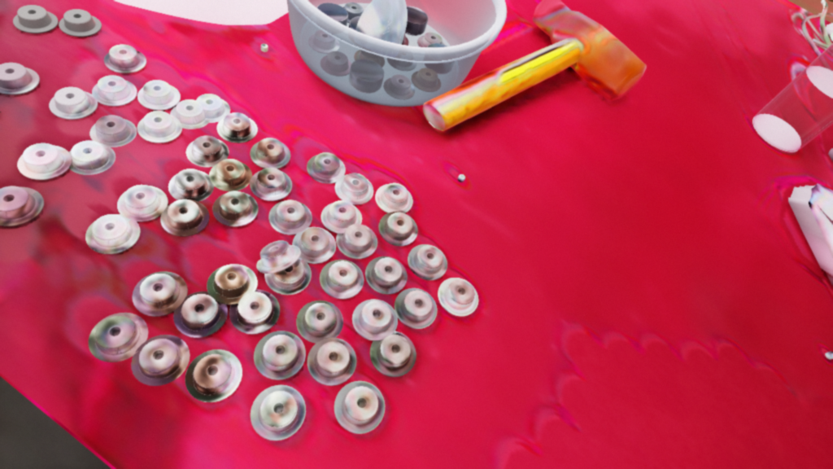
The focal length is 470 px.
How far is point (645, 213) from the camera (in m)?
0.490
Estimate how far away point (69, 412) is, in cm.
27.4
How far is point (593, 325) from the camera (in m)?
0.397
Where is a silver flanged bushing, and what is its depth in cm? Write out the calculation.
Position in the image: (358, 186)
Edges: (335, 188), (373, 188)
Size in the image = 373 - 335 = 38 px
True size: about 3.3 cm
Distance = focal length * true size / size in the image = 470 * 3.3 / 38 = 40.8 cm
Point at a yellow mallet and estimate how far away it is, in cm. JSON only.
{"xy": [503, 82], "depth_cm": 50.9}
